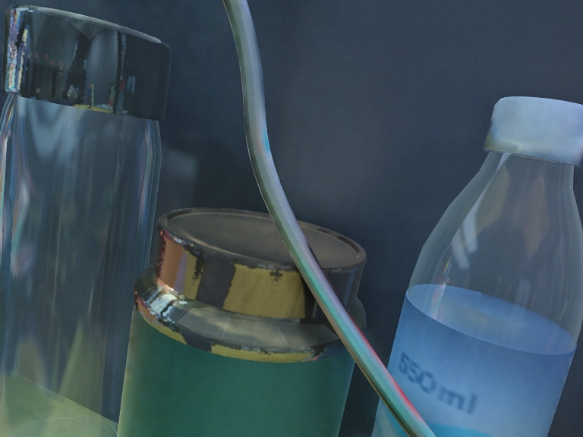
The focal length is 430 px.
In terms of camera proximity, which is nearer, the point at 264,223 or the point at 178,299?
the point at 178,299

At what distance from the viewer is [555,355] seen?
0.139m

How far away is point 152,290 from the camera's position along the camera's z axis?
162 mm

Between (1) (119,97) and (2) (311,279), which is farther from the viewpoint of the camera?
(1) (119,97)

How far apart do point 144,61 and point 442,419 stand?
175mm

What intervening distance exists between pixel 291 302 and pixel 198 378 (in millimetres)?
40

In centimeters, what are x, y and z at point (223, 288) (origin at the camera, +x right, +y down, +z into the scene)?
(-2.3, 2.3, 14.5)

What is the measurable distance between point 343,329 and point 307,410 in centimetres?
3.8

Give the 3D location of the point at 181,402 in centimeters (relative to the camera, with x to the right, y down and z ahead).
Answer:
(-3.8, 6.3, 15.0)

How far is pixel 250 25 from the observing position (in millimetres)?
136

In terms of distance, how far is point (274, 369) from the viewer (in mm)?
146

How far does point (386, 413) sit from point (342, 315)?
0.057 meters

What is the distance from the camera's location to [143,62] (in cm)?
17.5

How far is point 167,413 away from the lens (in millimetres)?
153

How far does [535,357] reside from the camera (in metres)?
0.138

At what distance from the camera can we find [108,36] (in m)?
0.163

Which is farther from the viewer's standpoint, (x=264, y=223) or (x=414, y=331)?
(x=264, y=223)
